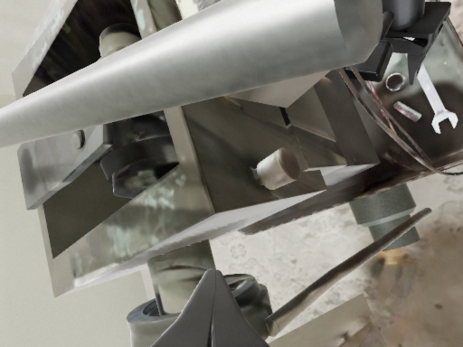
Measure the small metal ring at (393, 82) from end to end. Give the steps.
Physical size ~ 3.0 cm
Opposite edges: (389, 75), (403, 89)
Apparent size = sqrt((403 - 389)**2 + (89 - 75)**2) = 20 px
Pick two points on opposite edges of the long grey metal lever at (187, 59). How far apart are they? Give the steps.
Physical size ~ 1.5 cm
Opposite edges: (178, 21), (197, 101)
Apparent size = sqrt((197 - 178)**2 + (101 - 21)**2) = 82 px
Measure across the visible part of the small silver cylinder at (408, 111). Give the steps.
Physical size ~ 4.4 cm
Opposite edges: (395, 103), (419, 119)
Apparent size = sqrt((419 - 395)**2 + (119 - 103)**2) = 29 px
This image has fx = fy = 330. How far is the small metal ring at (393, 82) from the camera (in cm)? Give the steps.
Depth = focal length * physical size / apparent size = 330 * 3.0 / 20 = 49.5 cm
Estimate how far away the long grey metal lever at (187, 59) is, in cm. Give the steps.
Depth = focal length * physical size / apparent size = 330 * 1.5 / 82 = 6.0 cm
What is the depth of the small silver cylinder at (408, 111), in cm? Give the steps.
Depth = focal length * physical size / apparent size = 330 * 4.4 / 29 = 50.1 cm
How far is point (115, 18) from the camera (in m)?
0.331
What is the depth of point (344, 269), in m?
0.374
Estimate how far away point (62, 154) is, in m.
0.294
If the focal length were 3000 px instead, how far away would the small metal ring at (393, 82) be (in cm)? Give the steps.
Depth = focal length * physical size / apparent size = 3000 * 3.0 / 20 = 450.0 cm
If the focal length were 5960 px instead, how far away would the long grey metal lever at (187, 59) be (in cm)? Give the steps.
Depth = focal length * physical size / apparent size = 5960 * 1.5 / 82 = 109.0 cm
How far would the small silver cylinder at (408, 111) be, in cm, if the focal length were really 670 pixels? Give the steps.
Depth = focal length * physical size / apparent size = 670 * 4.4 / 29 = 101.7 cm
